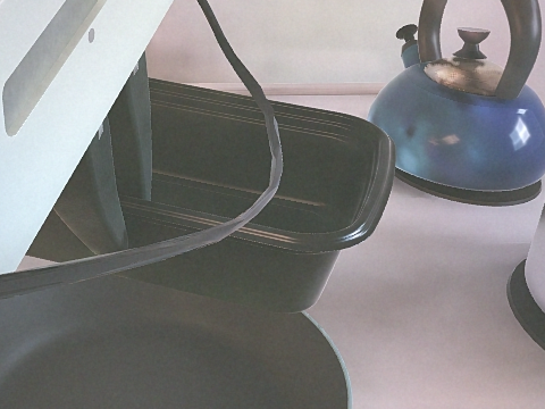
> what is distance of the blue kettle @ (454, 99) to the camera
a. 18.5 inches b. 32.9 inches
b.
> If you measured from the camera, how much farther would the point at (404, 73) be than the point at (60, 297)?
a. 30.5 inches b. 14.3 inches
b.
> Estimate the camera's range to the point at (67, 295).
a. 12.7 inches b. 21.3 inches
b.
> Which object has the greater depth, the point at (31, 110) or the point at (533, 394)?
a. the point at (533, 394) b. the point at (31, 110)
a.
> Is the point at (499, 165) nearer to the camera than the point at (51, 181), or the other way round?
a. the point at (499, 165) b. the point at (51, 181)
b.
